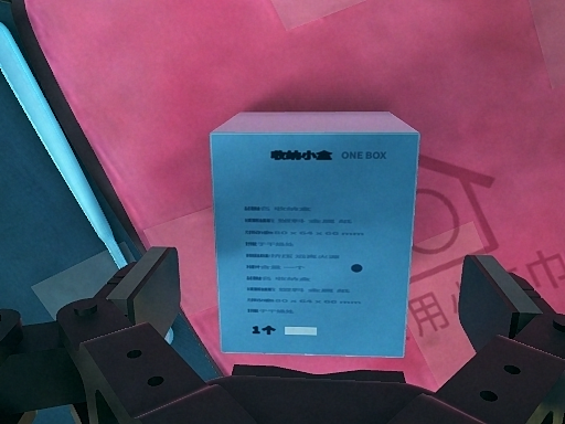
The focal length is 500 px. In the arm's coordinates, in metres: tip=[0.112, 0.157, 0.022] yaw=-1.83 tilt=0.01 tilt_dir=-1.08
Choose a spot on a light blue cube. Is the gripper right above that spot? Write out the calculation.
Light blue cube: at (319, 250)
Going straight down, the gripper lands at: (317, 246)
Error right in the image ≈ 0.001 m
Error up in the image ≈ -0.002 m
Image right, in the arm's axes = (cos(yaw), sin(yaw)) = (cos(-1.83), sin(-1.83)) = (-0.256, -0.967)
Image up, in the arm's axes = (-sin(yaw), cos(yaw)) = (0.967, -0.256)
Move = error right × image right + error up × image up = 0.001 × (-0.256, -0.967) + (-0.002) × (0.967, -0.256) = (-0.002, 0.000) m
Target = tip + move = (0.112, 0.157) + (-0.002, 0.000) = (0.110, 0.157) m
Distance to move = √((-0.002)² + 0.000²) = 0.002 m
Lined up (within 0.02 m)? 0.002 < 0.02, so yes
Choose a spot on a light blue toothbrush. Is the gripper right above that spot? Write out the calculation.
Light blue toothbrush: at (16, 70)
Going straight down, the gripper lands at: (317, 246)
Error right in the image ≈ -0.143 m
Error up in the image ≈ 0.058 m
Image right, in the arm's axes = (cos(yaw), sin(yaw)) = (cos(-1.83), sin(-1.83)) = (-0.256, -0.967)
Image up, in the arm's axes = (-sin(yaw), cos(yaw)) = (0.967, -0.256)
Move = error right × image right + error up × image up = -0.143 × (-0.256, -0.967) + 0.058 × (0.967, -0.256) = (0.093, 0.123) m
Target = tip + move = (0.112, 0.157) + (0.093, 0.123) = (0.205, 0.280) m
Distance to move = √(0.093² + 0.123²) = 0.154 m
Lined up (within 0.02 m)? 0.154 ≥ 0.02, so no
